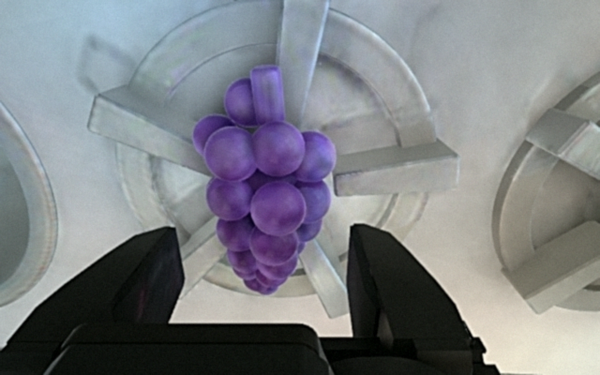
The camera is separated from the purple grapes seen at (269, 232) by 10 centimetres.
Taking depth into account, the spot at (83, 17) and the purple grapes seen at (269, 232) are 10 centimetres apart.
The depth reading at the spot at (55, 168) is 14 centimetres.
